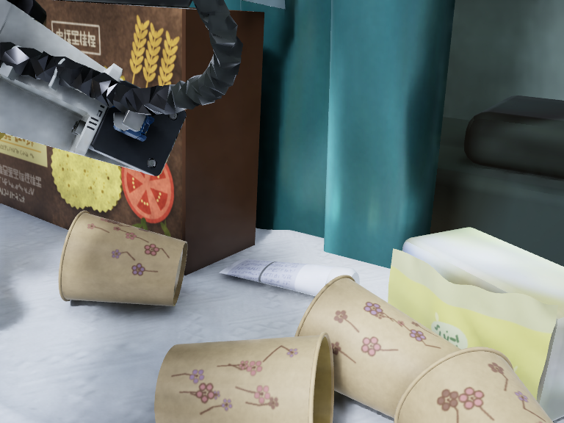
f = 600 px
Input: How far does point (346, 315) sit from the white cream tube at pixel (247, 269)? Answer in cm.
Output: 18.4 centimeters
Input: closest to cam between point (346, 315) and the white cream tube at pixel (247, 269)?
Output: Point (346, 315)
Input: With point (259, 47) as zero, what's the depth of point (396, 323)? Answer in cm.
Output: -19.2 centimeters
